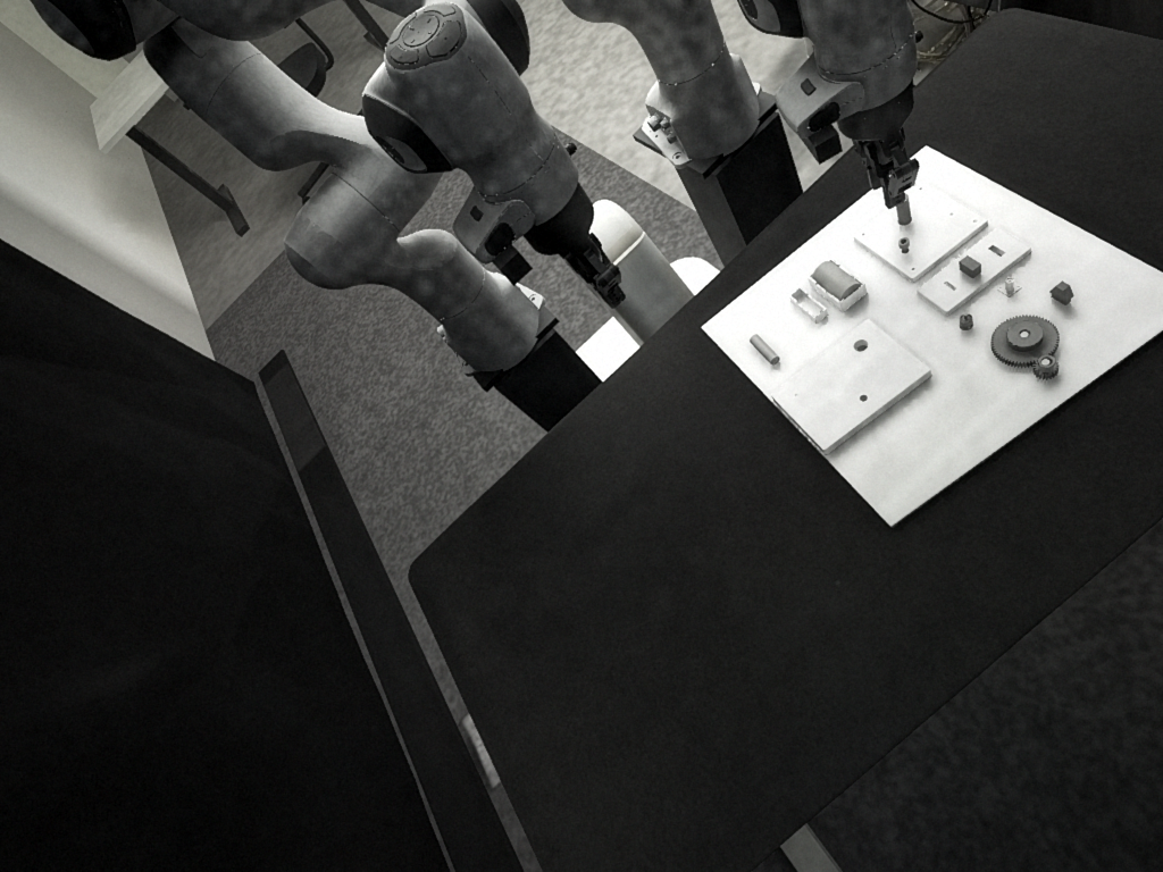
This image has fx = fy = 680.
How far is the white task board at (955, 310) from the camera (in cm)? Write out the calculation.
Actual span ≈ 38.8 cm
Edges: (802, 434), (1066, 221)
Apparent span = √((1066 - 802)² + (434 - 221)²) = 339 px
Depth = focal length · actual span / apparent span = 680 · 38.8 / 339 = 77.8 cm
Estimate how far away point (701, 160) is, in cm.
110.5
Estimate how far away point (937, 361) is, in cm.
78.3
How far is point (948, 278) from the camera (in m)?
0.811
